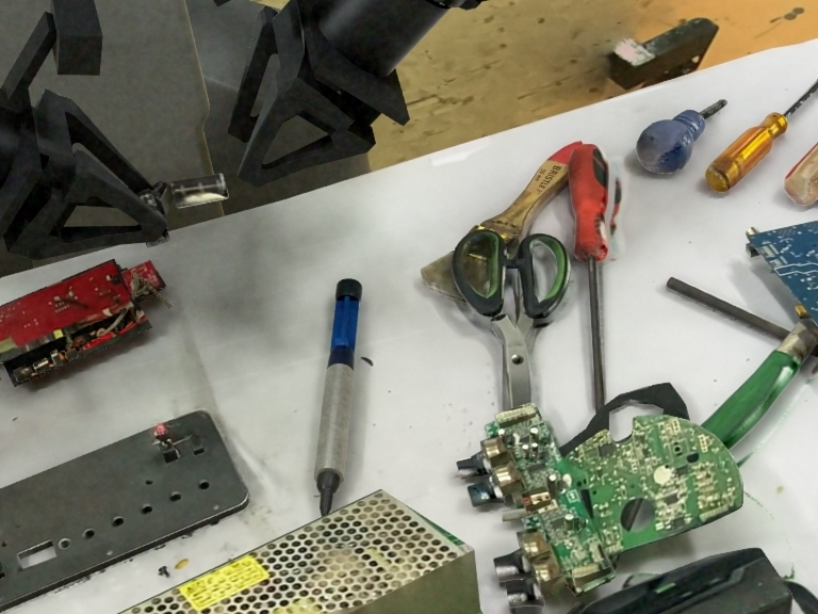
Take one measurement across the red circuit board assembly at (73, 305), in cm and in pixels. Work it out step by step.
True size ≈ 5.1 cm
Edge pixels: (62, 279), (93, 352)
Apparent size = √((93 − 62)² + (352 − 279)²) = 79 px
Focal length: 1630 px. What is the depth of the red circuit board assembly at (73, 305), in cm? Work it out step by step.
Depth = focal length × true size / apparent size = 1630 × 5.1 / 79 = 105.2 cm
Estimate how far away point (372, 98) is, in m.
0.879
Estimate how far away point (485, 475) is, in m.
0.939
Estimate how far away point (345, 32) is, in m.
0.882
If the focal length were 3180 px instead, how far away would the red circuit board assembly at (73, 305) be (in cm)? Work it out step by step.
Depth = focal length × true size / apparent size = 3180 × 5.1 / 79 = 205.3 cm
